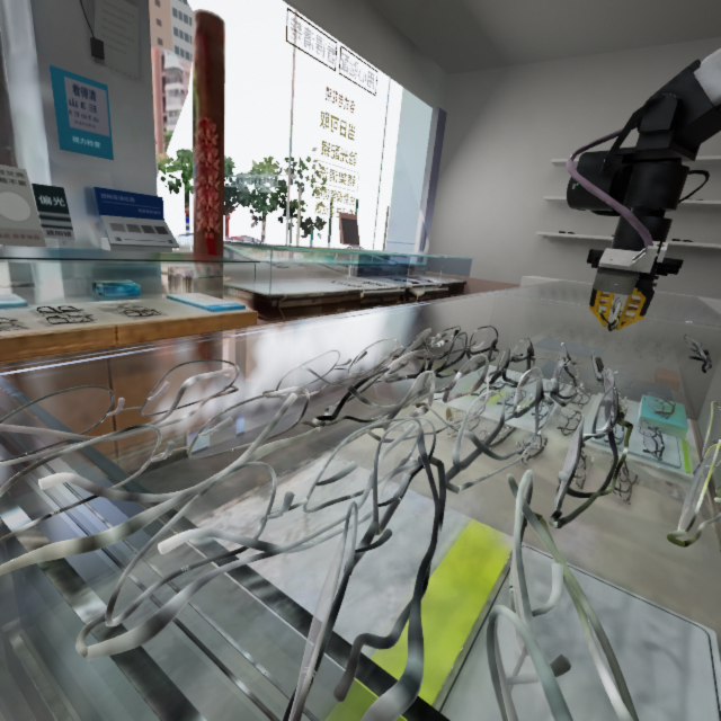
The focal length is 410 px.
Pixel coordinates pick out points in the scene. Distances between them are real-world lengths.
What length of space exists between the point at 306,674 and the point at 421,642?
41mm

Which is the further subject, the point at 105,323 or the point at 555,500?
the point at 105,323

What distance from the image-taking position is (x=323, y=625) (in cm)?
8.9

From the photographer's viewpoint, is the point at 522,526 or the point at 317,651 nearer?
the point at 317,651

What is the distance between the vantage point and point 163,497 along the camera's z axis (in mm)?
158

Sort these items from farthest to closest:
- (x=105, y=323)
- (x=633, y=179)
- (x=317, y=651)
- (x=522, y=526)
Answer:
(x=105, y=323)
(x=633, y=179)
(x=522, y=526)
(x=317, y=651)

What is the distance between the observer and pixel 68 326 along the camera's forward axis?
1.353m

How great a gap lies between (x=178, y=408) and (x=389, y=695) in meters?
0.198

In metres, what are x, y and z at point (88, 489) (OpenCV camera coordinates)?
(-0.095, 0.045, 0.144)

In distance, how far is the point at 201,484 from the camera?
168 millimetres

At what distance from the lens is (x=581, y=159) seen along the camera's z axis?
55.7 centimetres

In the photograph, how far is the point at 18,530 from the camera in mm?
140

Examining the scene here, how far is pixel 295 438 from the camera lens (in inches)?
8.45

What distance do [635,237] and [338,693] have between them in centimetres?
58.7

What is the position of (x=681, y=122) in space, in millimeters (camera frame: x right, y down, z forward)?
(353, -262, 452)

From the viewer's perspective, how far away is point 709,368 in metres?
0.481

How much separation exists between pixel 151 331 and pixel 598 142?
1470mm
